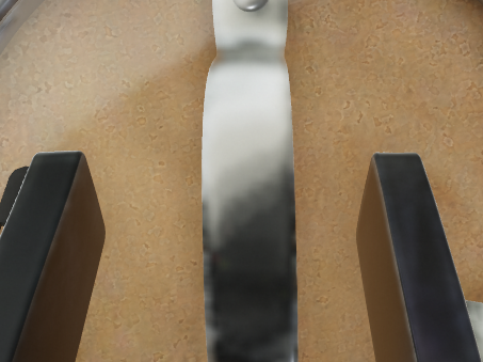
How much space is there between your fingertips and the spot at <230, 36>, in inches? Reply in plain English.
The gap between the jaw tips and the spot at <230, 36> is about 1.7 inches.
